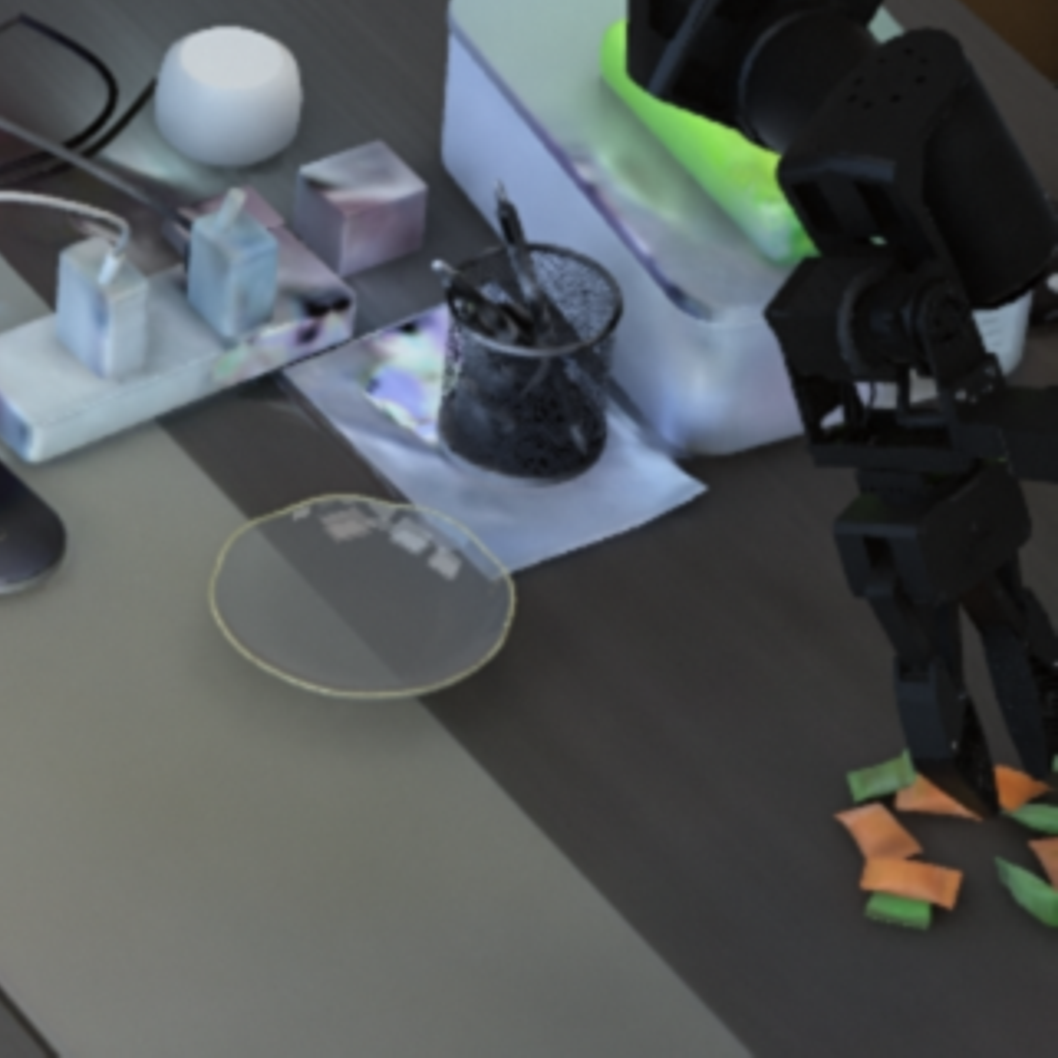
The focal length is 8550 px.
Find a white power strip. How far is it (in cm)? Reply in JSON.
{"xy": [28, 390], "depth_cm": 445.6}
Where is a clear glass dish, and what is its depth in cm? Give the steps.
Position in the image: (298, 621)
Edge pixels: (214, 572), (506, 627)
Span in pixels = √((506 - 214)² + (627 - 572)²) = 297 px
Actual span ≈ 15.2 cm
Distance from the camera = focal length · actual span / span in pixels = 8550 · 15.2 / 297 = 437.6 cm
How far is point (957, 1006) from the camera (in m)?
4.170
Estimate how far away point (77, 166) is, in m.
4.649
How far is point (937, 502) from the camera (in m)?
4.093
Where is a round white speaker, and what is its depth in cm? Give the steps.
Position in the image: (252, 113)
Edge pixels: (154, 97), (303, 97)
Span in pixels = 303 - 154 = 149 px
Actual span ≈ 8.1 cm
Distance from the camera = focal length · actual span / span in pixels = 8550 · 8.1 / 149 = 464.8 cm
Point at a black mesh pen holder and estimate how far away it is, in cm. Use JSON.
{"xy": [489, 433], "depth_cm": 443.8}
